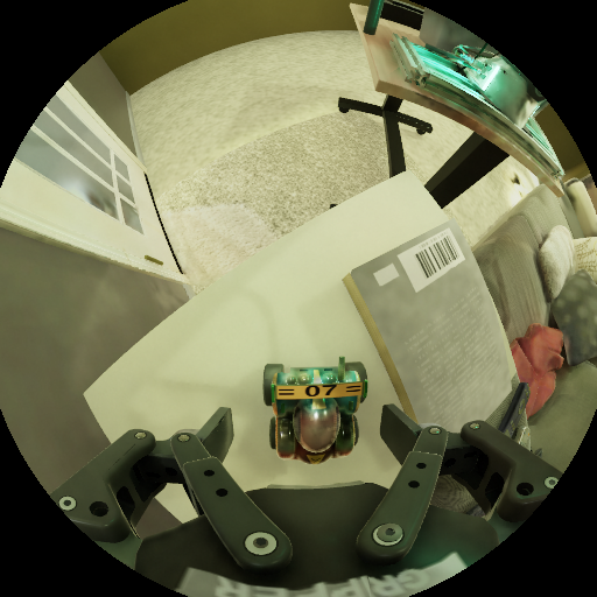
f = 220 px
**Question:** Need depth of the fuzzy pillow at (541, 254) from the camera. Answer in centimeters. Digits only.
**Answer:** 52.8

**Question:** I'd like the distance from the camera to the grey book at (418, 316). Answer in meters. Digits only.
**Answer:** 0.125

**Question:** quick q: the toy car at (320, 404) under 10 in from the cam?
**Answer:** yes

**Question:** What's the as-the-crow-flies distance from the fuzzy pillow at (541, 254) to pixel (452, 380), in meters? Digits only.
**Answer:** 1.094

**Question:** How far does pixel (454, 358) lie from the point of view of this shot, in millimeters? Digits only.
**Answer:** 124

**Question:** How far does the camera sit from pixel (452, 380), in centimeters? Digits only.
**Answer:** 12.2

